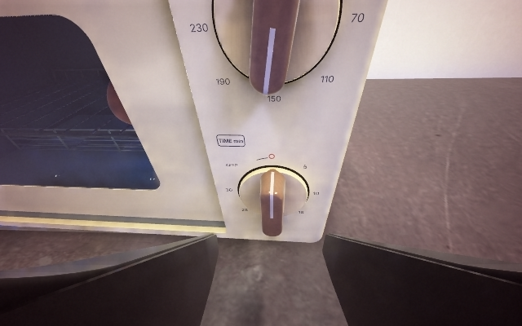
(1) Verify: TCP axis passes within 46 millimeters of the spot at [325, 50].
Solution: no
(2) Distance and direction, both horizontal and vertical, from the gripper's aim to the spot at [168, 22] in mm?
Solution: 36 left / 86 up
(3) How far does the arm still need to advance before the fingertips are even with the spot at [325, 50] in mm? Leave out the unit.
Solution: 6
(4) side-to-side offset of the spot at [460, 126] from fingertips
I need it in mm.
Solution: 292 right
(5) How much does the wrist need to advance for the fingertips to be even with the spot at [460, 126] in mm? Leave out the unit.
Solution: 225
